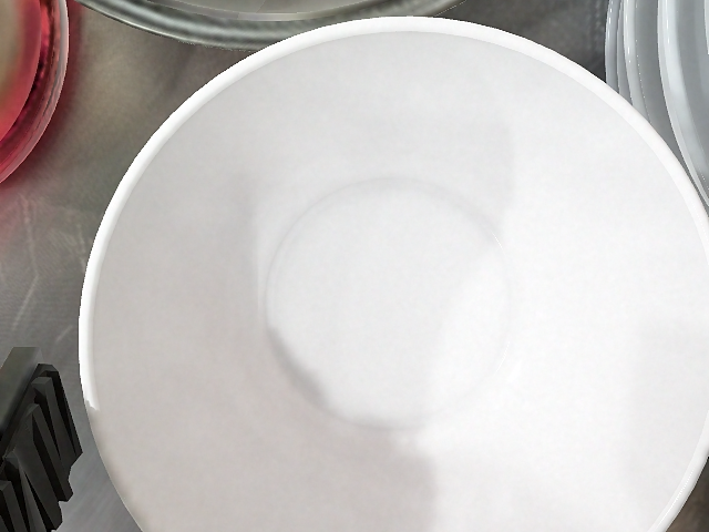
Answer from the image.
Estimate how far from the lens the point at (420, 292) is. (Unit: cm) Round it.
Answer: Close to 16 cm.
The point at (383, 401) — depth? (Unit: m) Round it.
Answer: About 0.16 m from the camera.
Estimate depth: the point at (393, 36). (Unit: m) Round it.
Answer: It's roughly 0.11 m from the lens.
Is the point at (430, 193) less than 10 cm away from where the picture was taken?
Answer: no
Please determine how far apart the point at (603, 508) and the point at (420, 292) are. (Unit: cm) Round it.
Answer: I'd say 5 cm.
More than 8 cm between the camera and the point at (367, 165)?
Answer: yes
